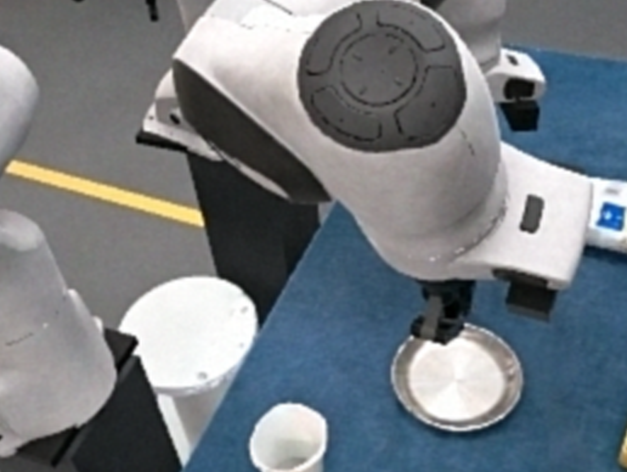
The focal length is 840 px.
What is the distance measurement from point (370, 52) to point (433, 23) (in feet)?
0.097

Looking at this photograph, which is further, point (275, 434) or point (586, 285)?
point (586, 285)

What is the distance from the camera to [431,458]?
0.847 m

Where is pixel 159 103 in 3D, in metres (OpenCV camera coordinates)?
(-0.227, -0.197, 1.236)

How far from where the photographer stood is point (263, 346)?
96.8cm

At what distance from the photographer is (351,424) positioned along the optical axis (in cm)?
88.4

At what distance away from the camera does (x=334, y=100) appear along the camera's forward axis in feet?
1.122

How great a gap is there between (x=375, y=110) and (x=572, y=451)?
611 mm

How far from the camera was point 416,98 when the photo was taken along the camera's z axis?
0.337 metres

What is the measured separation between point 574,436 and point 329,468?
0.251 meters

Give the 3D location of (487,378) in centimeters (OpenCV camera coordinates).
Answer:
(18.9, 15.3, 90.6)

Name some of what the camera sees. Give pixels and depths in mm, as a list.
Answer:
- metal plate (445, 380): 910 mm
- white paper cup (297, 444): 844 mm

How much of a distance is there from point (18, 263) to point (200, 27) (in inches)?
16.73

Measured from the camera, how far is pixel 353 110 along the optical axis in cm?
34.0

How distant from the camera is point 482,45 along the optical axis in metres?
0.771

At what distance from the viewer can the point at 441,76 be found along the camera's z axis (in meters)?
0.339

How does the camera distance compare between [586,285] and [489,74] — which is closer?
[489,74]
